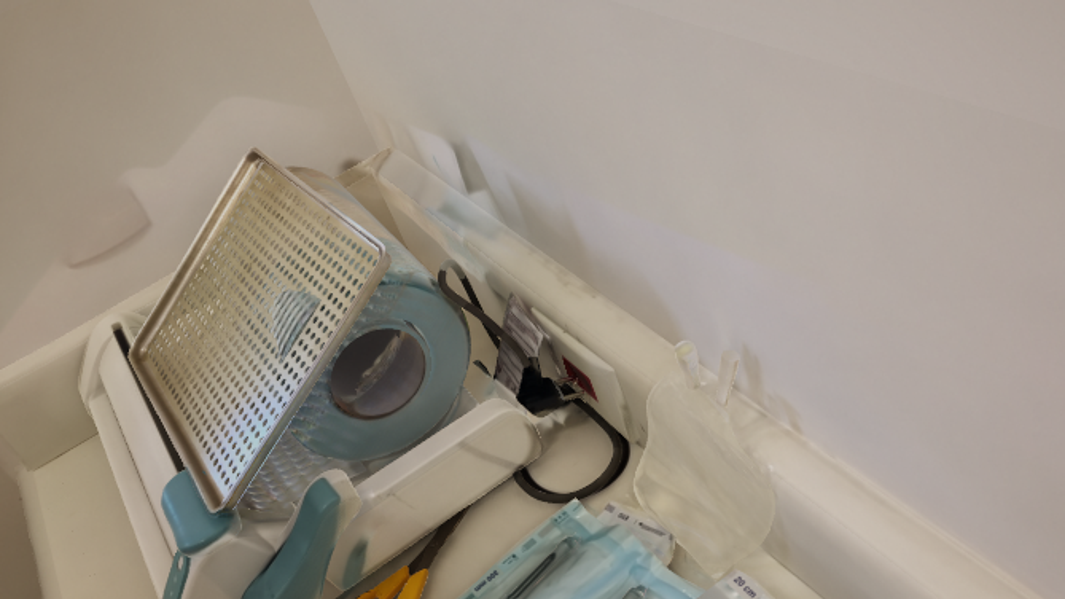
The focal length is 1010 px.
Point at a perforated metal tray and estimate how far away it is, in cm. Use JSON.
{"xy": [175, 422], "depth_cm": 80.6}
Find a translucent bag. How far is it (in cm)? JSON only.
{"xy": [715, 510], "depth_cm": 66.5}
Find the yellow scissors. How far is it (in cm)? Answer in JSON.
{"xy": [387, 587], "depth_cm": 75.2}
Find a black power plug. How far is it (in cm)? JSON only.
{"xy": [535, 389], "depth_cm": 81.1}
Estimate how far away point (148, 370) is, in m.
0.884
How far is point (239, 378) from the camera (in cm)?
77.2
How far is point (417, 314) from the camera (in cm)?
78.7
